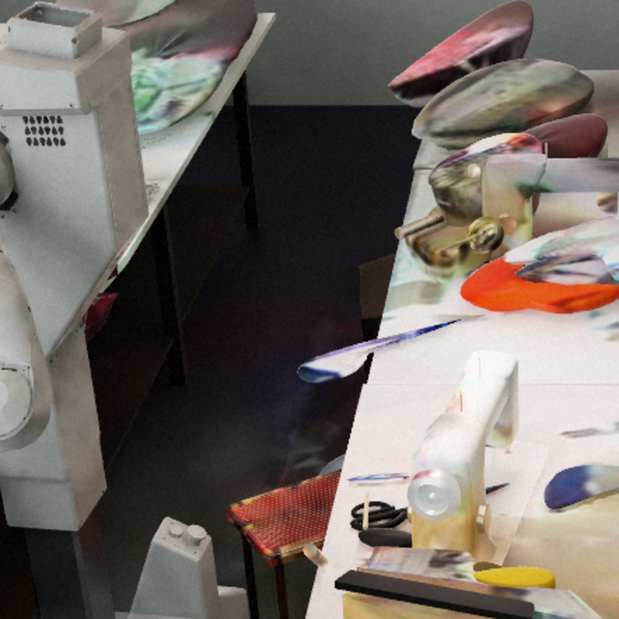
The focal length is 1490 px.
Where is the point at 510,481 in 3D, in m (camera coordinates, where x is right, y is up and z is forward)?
(0.388, -0.331, 2.884)

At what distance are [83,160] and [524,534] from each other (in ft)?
3.404

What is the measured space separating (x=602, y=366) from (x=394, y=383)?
0.459 metres

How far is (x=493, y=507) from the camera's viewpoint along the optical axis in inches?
110.45

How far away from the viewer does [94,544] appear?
3.060 m

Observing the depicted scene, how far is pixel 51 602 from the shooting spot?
3061 mm

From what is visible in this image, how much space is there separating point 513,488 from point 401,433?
31.1cm

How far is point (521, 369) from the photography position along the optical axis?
10.814 ft

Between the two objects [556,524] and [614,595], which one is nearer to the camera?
[614,595]

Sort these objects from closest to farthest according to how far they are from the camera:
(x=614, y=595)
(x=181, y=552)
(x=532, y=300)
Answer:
(x=614, y=595) < (x=181, y=552) < (x=532, y=300)

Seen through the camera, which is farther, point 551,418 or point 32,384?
point 551,418

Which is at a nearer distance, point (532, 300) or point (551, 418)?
point (551, 418)

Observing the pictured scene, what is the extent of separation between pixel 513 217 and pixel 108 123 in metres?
1.479

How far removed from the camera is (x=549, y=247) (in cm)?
368.9

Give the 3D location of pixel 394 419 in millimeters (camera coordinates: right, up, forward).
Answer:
(178, -231, 3137)

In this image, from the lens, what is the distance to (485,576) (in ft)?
8.029

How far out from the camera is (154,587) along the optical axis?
2.999 metres

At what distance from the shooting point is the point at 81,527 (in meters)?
2.992

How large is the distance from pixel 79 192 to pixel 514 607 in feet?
3.329

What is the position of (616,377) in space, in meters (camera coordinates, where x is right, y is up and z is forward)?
(0.663, -0.147, 3.229)

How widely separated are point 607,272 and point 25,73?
1.651 m

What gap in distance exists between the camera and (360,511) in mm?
2830

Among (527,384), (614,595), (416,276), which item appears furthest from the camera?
(416,276)
